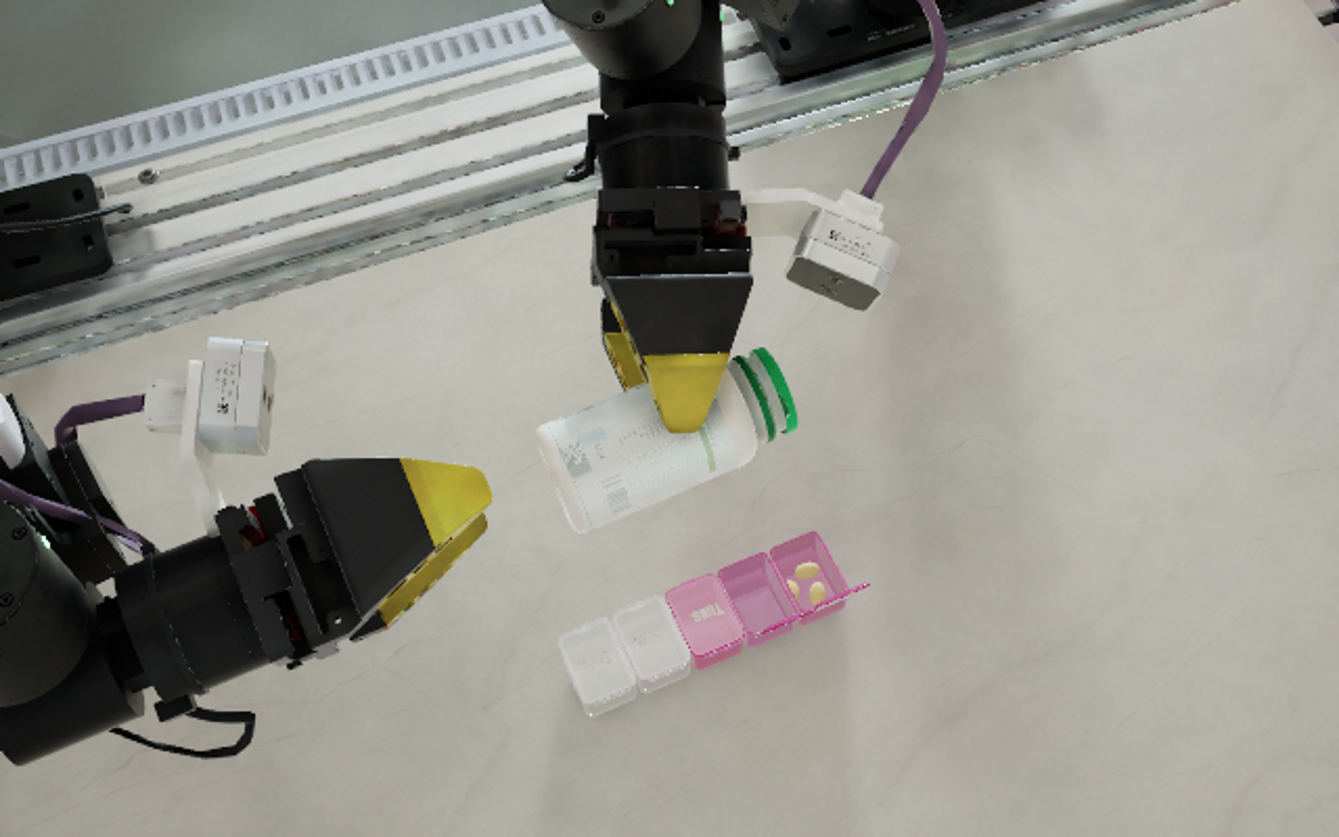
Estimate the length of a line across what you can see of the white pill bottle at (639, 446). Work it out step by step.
Actual span ≈ 10.7 cm
Edges: (552, 483), (786, 384)
Span in the image = sqrt((786 - 552)^2 + (483 - 384)^2) = 254 px
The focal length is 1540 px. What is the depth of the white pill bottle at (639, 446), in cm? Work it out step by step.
Depth = focal length * actual span / span in the image = 1540 * 10.7 / 254 = 64.9 cm
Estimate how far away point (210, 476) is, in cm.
62.5
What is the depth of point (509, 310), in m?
0.877
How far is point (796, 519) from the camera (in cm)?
80.7
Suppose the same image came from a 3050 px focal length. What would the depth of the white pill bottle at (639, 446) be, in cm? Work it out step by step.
Depth = focal length * actual span / span in the image = 3050 * 10.7 / 254 = 128.5 cm
